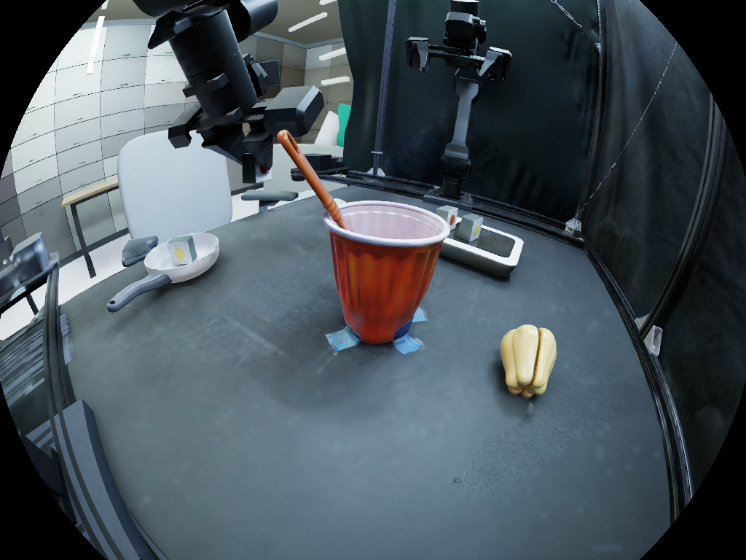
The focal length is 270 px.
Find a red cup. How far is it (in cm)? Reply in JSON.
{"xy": [385, 259], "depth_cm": 17.4}
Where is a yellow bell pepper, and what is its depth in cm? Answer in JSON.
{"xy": [548, 352], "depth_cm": 17.8}
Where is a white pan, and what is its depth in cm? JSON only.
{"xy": [156, 265], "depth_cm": 30.0}
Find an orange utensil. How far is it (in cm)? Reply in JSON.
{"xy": [299, 160], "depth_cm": 16.2}
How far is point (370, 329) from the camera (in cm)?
22.1
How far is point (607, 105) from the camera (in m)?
0.447
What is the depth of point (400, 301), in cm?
20.0
